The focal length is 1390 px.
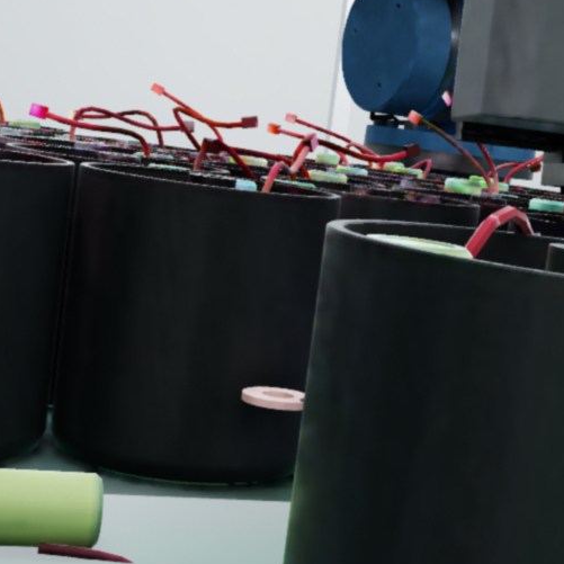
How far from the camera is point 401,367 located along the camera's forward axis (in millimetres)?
164

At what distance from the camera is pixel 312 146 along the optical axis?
1.560 feet

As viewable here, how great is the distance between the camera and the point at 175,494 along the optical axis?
0.37m

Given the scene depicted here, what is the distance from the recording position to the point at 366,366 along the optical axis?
16.9cm

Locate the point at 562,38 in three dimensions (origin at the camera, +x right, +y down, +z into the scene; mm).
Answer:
(68, -59, 336)

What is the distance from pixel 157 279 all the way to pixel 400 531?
214 mm

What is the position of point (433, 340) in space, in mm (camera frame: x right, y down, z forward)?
(18, 7, 161)

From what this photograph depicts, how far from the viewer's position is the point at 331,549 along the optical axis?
0.17 meters

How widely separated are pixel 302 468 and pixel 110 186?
0.20 m

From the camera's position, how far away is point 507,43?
337 millimetres

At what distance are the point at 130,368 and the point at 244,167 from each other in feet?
0.44

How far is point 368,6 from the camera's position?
96.8 centimetres

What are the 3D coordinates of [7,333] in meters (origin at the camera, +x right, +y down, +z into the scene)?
(-0.071, 0.013, 0.370)

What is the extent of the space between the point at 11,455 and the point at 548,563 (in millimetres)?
248

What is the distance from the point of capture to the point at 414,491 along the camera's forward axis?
0.533 feet

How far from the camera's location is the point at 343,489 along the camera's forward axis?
0.563ft

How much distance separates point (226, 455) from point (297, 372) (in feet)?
0.10
